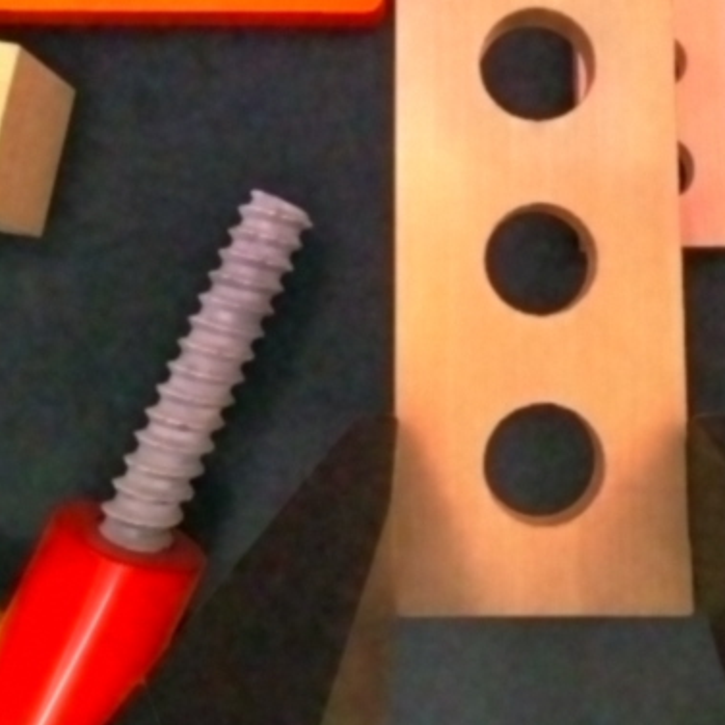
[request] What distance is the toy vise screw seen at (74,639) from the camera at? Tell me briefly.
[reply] I'd estimate 11.8cm.
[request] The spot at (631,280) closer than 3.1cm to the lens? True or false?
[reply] false
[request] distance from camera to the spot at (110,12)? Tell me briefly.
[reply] I'd say 14.0cm.
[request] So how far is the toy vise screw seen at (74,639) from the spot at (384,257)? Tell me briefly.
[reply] That's roughly 7.6cm.
